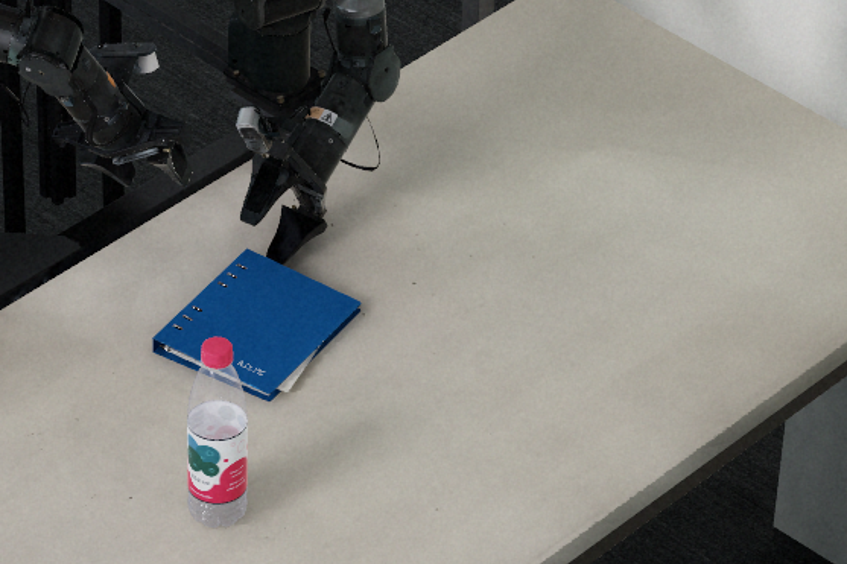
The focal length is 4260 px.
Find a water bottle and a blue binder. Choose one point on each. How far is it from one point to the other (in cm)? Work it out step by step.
Water bottle: at (213, 503), depth ≈ 443.1 cm
Blue binder: at (294, 318), depth ≈ 470.2 cm
Offset in the image plane ≈ 21.1 cm
Depth offset = 470.2 − 443.1 = 27.1 cm
Straight-line distance = √(offset in the image plane² + depth offset²) = √(21.1² + 27.1²) = 34.3 cm
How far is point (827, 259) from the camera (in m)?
4.861
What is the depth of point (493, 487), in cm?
453.4
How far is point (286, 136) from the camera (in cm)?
477.7
